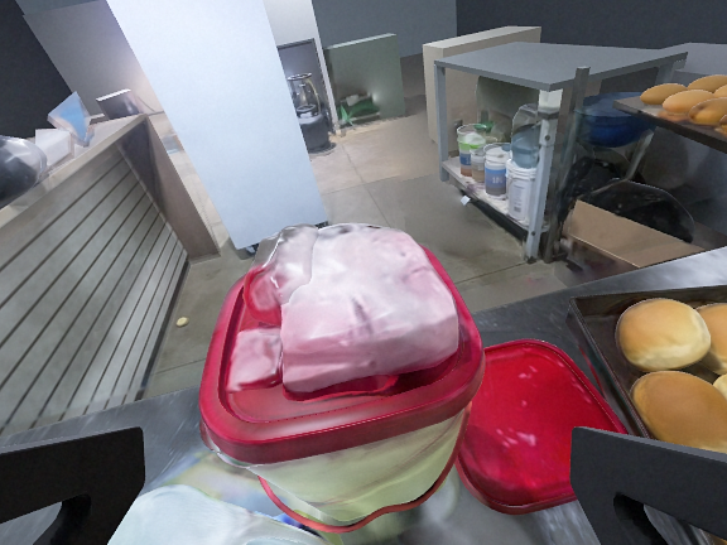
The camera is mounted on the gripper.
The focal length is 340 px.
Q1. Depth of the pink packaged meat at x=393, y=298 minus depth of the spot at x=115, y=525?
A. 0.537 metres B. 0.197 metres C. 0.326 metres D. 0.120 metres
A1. D

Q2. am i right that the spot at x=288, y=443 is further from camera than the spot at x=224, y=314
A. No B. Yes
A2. A

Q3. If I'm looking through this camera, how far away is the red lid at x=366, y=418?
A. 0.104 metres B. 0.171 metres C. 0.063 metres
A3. B

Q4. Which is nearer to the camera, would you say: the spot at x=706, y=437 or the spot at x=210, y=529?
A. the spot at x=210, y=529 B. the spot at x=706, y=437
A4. A

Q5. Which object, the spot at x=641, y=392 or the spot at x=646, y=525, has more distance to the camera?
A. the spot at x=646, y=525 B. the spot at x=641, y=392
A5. B

